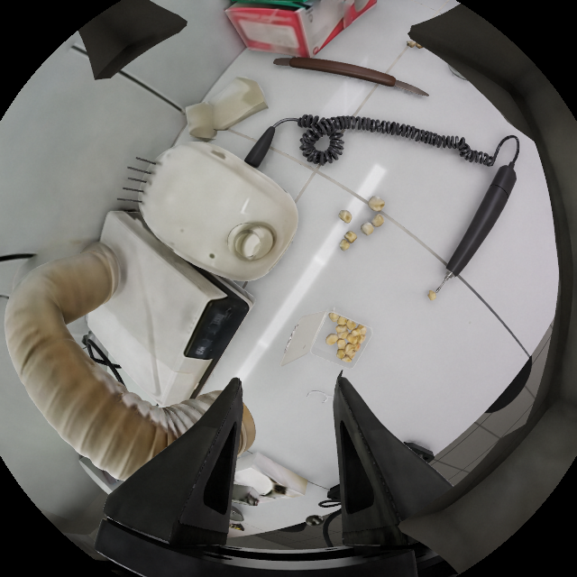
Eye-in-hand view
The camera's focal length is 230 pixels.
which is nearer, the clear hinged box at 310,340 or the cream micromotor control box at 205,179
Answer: cream micromotor control box
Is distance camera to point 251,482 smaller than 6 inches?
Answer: No.
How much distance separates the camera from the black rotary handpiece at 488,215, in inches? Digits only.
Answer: 6
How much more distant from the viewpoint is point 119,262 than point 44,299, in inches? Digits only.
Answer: 4
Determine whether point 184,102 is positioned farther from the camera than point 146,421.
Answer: Yes.
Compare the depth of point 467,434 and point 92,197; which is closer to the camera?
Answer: point 92,197
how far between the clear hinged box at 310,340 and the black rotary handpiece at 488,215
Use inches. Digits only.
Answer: 9
